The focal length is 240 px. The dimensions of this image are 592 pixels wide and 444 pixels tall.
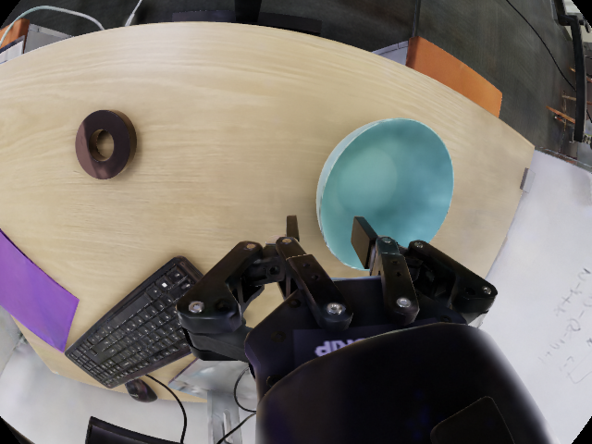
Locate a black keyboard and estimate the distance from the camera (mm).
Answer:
[116, 340], 299 mm

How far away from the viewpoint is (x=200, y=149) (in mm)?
235

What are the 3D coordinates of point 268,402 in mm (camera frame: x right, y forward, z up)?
(-6, 44, -40)

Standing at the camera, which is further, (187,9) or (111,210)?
(187,9)

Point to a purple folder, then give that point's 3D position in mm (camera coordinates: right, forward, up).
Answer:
[34,288], at (-459, 238, -116)

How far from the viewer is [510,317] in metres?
0.412

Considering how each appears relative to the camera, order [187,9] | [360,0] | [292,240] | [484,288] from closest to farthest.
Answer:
[484,288] → [292,240] → [187,9] → [360,0]

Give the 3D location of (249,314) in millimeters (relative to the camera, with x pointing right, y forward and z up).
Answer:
(-71, 350, -142)

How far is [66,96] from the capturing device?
0.536 feet

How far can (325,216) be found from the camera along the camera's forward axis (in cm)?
27.7

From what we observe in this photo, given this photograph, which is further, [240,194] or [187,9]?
[187,9]

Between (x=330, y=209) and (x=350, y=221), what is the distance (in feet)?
0.117

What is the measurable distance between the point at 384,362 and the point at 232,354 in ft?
0.196

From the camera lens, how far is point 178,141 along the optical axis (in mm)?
226

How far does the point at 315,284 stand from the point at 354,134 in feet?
0.513

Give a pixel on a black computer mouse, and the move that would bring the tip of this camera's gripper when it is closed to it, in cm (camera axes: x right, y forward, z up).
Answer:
(143,394), offset (-35.9, 19.7, -38.0)

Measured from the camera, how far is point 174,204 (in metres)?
0.254

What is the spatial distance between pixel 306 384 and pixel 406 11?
142.3cm

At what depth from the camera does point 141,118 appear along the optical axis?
205mm

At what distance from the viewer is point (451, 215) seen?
354 millimetres
